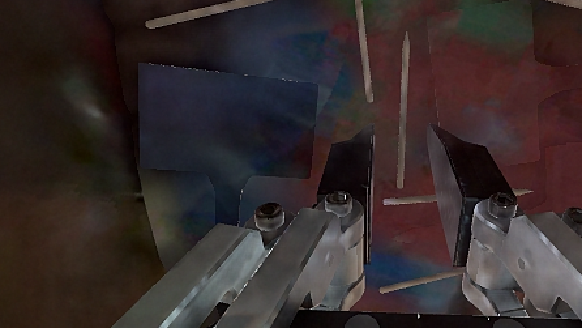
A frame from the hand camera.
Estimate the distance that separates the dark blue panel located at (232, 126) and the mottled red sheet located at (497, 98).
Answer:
101 mm
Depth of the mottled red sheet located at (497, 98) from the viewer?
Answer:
115 mm
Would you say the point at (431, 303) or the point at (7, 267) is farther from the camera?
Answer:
The point at (431, 303)
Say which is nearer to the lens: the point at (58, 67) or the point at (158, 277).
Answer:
The point at (58, 67)
